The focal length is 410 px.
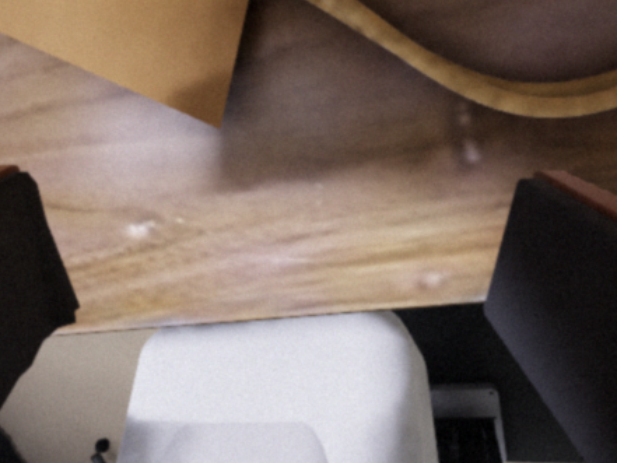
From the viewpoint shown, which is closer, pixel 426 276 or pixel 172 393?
pixel 426 276

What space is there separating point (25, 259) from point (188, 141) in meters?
0.051

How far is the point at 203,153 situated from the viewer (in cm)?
10.0

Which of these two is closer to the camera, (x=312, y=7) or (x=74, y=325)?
(x=312, y=7)

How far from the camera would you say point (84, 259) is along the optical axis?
12.4cm

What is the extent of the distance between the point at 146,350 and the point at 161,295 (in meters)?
0.381

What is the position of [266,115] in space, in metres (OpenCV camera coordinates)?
(-0.010, -0.027, 0.093)

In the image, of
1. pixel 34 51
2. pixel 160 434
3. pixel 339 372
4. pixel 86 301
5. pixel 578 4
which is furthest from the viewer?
pixel 160 434

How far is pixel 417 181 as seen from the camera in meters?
0.092

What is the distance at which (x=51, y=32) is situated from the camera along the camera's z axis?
86 millimetres

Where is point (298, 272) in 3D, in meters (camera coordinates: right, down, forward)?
(-0.003, 0.011, 0.109)

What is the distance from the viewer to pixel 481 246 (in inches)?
3.76

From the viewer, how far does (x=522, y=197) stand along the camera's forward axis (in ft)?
0.200

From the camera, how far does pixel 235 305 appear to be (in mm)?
119

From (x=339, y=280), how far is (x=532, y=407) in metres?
0.784

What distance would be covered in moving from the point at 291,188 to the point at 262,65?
2.9 centimetres

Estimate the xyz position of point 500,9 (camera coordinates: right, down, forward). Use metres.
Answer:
(0.035, -0.041, 0.075)

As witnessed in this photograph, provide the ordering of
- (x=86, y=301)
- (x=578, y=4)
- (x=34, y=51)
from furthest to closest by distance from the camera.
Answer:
1. (x=86, y=301)
2. (x=34, y=51)
3. (x=578, y=4)

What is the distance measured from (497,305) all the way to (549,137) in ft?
0.126

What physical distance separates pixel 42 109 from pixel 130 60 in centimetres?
3.7

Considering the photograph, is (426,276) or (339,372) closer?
(426,276)

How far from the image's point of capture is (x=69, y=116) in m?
0.103

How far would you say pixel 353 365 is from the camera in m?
0.364
